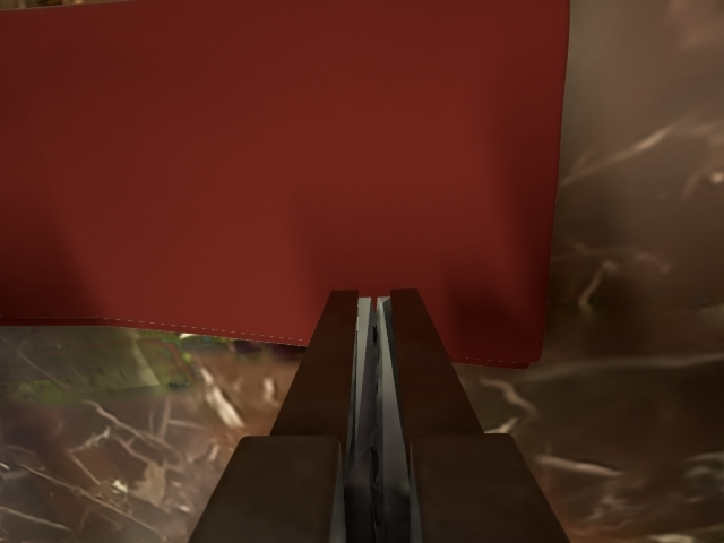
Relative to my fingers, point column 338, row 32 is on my left.
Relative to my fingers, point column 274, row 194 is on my left.
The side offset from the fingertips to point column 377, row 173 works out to 0.001 metres to the right.
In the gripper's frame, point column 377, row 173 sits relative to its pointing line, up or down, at 0.017 metres up.
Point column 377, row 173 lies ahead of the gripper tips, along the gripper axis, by 0.080 metres.
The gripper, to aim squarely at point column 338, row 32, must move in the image up.
